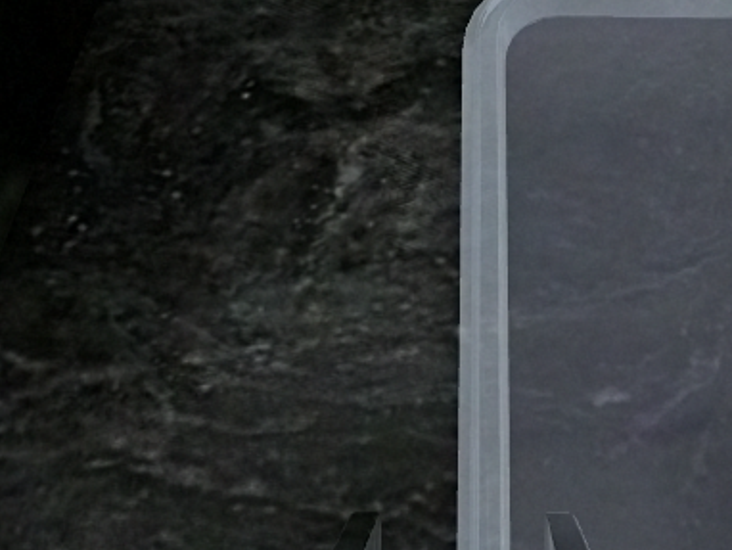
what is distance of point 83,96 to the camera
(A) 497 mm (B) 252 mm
B
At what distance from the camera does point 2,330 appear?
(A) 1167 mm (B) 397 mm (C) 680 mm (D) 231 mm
D
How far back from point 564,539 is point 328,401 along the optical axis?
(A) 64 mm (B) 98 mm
A
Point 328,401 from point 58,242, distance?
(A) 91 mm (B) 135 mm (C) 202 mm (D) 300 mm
A
